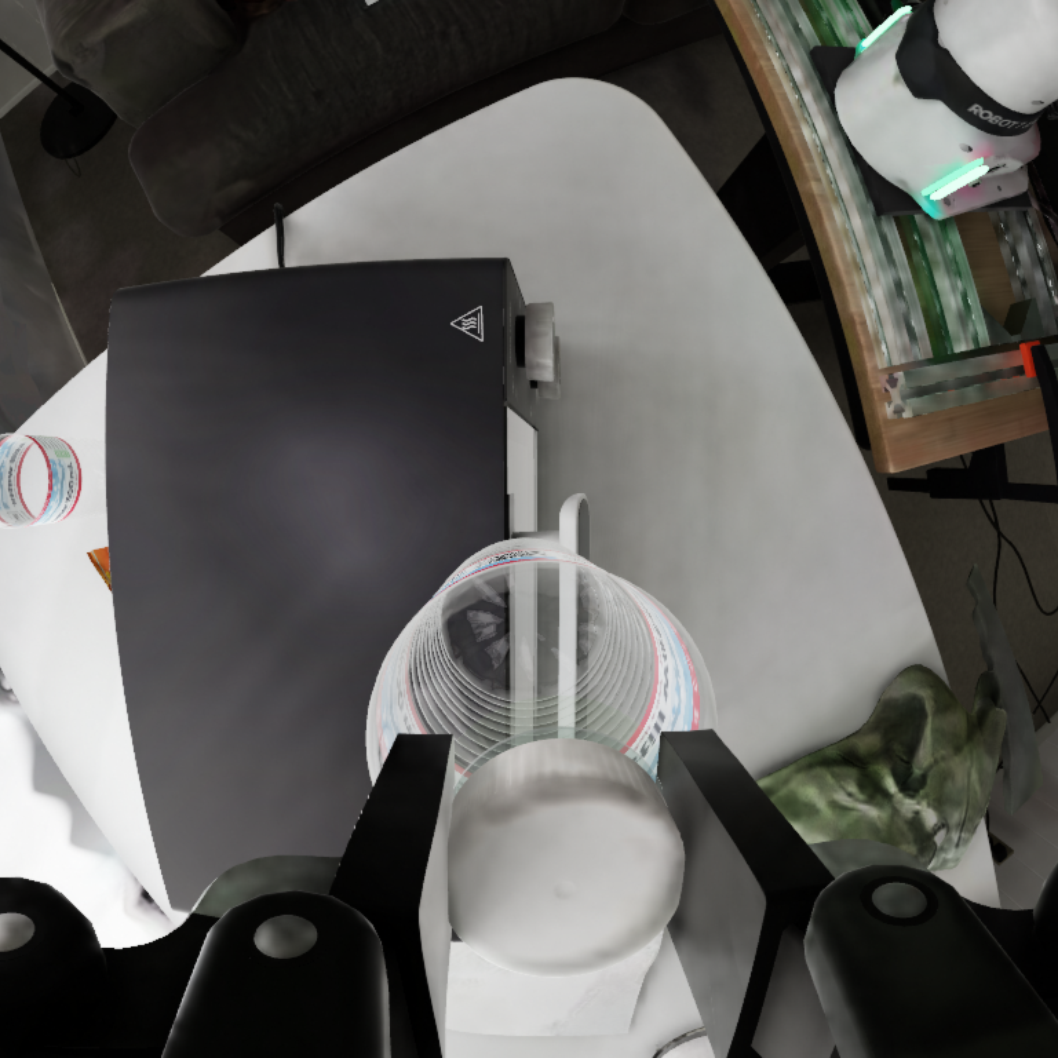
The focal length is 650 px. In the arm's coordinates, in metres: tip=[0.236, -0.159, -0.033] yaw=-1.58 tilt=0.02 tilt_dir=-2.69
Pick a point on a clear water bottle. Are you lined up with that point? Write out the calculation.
Clear water bottle: at (24, 485)
Going straight down, the gripper lands at: (552, 787)
Gap right in the image ≈ -0.301 m
Gap up in the image ≈ 0.040 m
Image right, in the arm's axes = (cos(yaw), sin(yaw)) = (cos(-1.58), sin(-1.58)) = (-0.009, -1.000)
Image up, in the arm's axes = (-sin(yaw), cos(yaw)) = (1.000, -0.009)
Move = gap right × image right + gap up × image up = -0.301 × (-0.009, -1.000) + 0.040 × (1.000, -0.009) = (0.043, 0.301) m
Target = tip + move = (0.236, -0.159) + (0.043, 0.301) = (0.279, 0.142) m
Length of the move = √(0.043² + 0.301²) = 0.304 m
Lined up (within 0.02 m)? 0.304 ≥ 0.02, so no
